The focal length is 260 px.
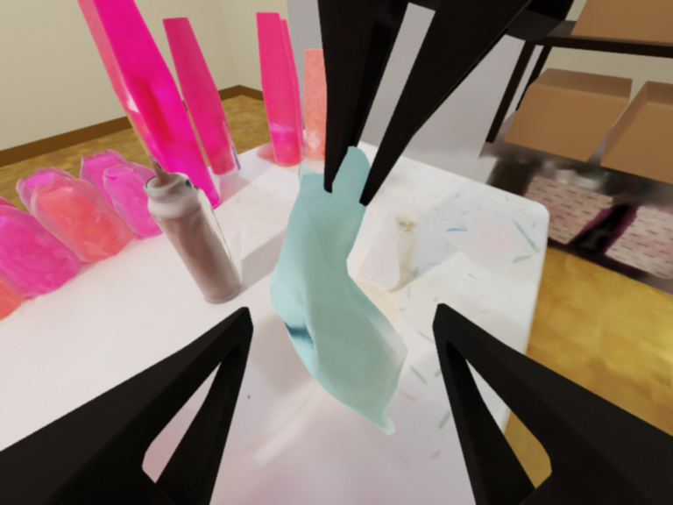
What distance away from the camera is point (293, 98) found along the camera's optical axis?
0.607 meters

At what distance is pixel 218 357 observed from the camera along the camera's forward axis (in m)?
0.086

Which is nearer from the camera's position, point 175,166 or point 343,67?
point 343,67

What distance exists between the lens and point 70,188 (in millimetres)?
422

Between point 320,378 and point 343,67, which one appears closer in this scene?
point 343,67

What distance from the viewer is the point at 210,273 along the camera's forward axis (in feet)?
1.204

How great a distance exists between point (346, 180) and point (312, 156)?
0.673m

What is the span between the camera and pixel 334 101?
78 millimetres

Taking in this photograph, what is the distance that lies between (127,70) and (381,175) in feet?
1.666

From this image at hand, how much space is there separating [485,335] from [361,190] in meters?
0.065

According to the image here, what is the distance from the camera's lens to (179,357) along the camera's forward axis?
7.4 centimetres

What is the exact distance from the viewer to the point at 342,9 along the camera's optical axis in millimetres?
64

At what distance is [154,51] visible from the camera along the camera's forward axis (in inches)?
15.65

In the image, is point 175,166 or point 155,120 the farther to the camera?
point 175,166

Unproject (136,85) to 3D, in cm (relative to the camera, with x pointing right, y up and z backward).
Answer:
(-30.7, 25.6, -40.3)

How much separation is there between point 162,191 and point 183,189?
2.0 cm

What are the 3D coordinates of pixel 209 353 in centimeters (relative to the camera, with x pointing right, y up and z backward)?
(-3.9, -3.1, -8.1)

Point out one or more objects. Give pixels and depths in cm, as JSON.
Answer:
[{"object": "brown squeeze bottle", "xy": [192, 229], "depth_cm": 31.1}, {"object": "blue crumpled cloth", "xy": [326, 227], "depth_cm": 9.1}, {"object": "wrapped cup", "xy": [69, 203], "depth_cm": 39.9}]
